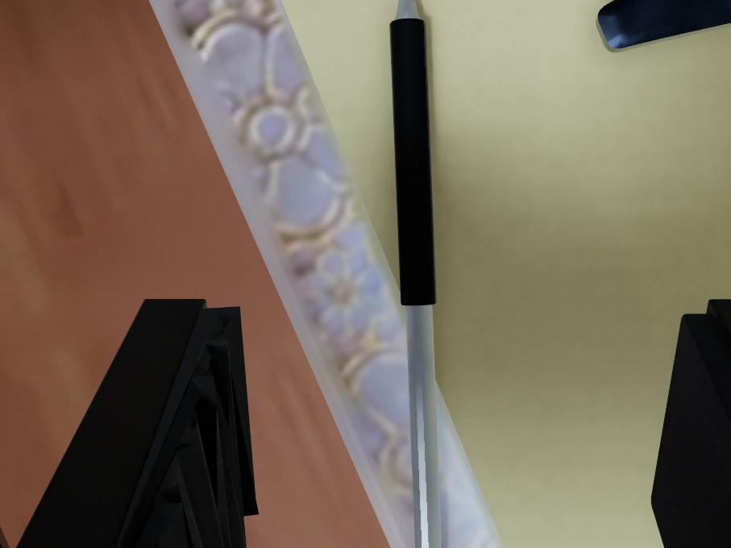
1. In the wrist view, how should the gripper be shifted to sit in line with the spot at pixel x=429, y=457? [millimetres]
left 2 mm, down 46 mm
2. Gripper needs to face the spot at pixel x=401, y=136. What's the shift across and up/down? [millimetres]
left 7 mm, up 4 mm
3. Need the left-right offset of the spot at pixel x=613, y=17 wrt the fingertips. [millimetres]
right 28 mm
